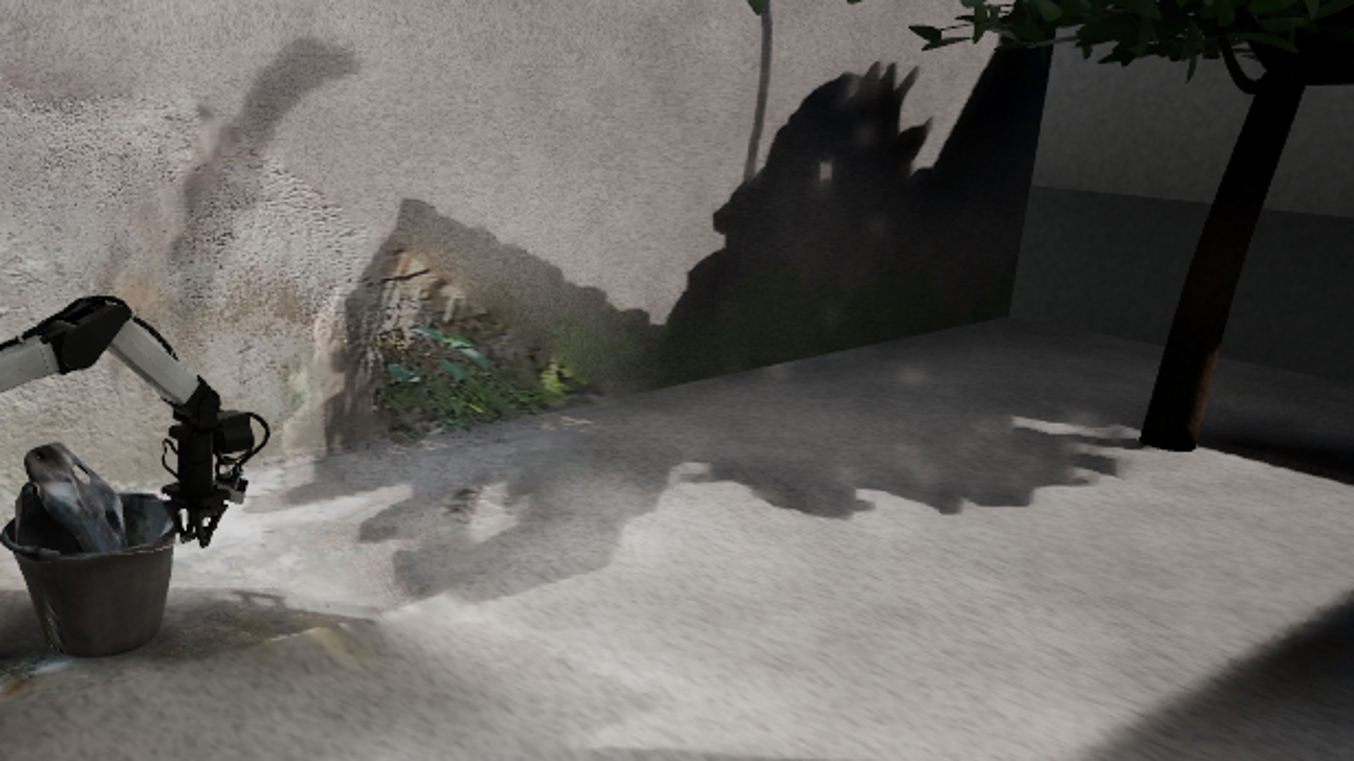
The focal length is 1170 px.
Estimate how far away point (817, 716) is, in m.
1.90
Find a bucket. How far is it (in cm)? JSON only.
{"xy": [71, 591], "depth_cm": 192.7}
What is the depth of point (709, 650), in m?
2.10
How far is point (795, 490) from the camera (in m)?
2.95
